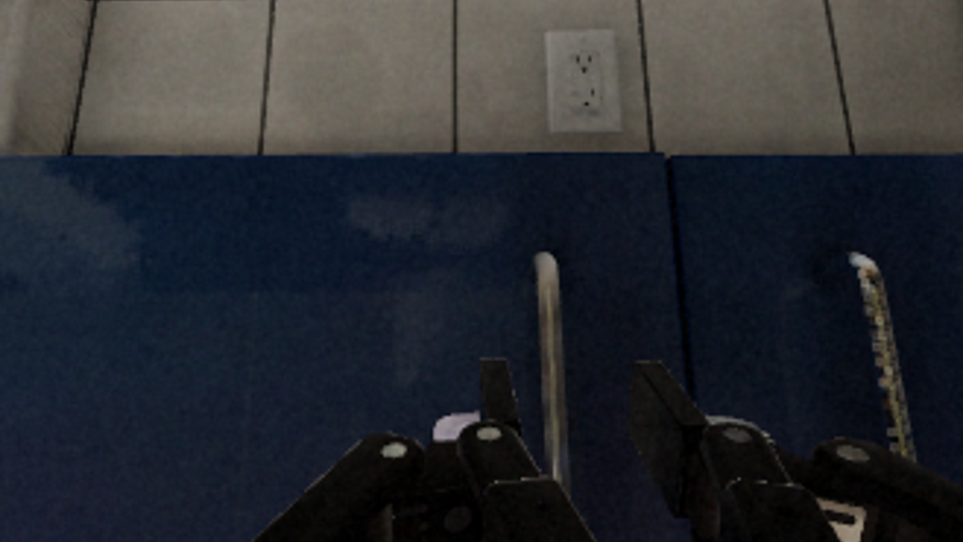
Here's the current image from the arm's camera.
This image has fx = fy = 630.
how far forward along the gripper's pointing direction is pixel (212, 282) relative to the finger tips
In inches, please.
2.8 in
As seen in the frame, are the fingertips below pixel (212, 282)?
yes
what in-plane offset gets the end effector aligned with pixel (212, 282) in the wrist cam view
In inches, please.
left: 4.8 in and up: 0.4 in
